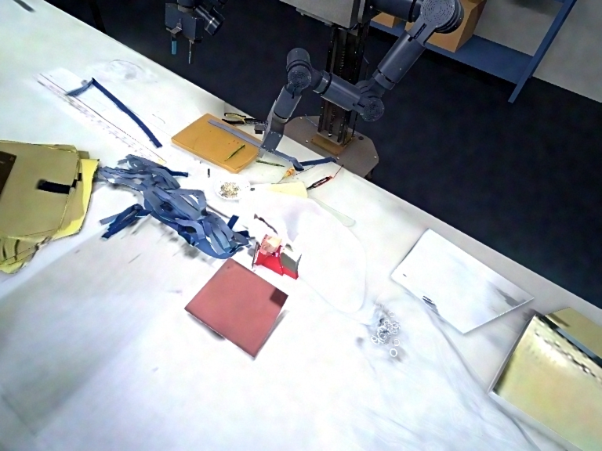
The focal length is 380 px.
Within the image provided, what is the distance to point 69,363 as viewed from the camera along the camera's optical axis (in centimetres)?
86.8

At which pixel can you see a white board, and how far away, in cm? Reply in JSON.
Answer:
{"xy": [461, 289], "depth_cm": 105.8}

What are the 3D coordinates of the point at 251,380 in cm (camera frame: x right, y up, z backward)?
(-11.3, -35.4, -87.5)

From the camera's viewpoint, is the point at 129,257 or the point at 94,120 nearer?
the point at 129,257

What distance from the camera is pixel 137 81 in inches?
61.49

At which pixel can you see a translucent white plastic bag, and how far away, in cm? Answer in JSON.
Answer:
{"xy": [335, 261], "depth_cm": 104.9}

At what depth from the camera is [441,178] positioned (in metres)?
2.487

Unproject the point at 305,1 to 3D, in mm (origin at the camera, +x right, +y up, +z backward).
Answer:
(14, 744, -1279)

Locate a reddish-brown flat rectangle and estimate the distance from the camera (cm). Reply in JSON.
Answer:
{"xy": [242, 301], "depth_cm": 99.3}

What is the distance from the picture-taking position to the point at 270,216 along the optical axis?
1090mm

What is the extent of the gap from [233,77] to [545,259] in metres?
2.485

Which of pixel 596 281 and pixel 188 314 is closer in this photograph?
pixel 188 314

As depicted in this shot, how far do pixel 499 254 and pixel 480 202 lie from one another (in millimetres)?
1351

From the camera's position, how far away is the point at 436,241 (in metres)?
1.155

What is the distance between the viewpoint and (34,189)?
3.651 feet

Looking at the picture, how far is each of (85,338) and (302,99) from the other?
2404mm

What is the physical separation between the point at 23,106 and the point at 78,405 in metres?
1.145

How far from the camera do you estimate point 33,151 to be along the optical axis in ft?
3.769

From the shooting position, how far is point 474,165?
102.11 inches

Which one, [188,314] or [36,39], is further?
[36,39]
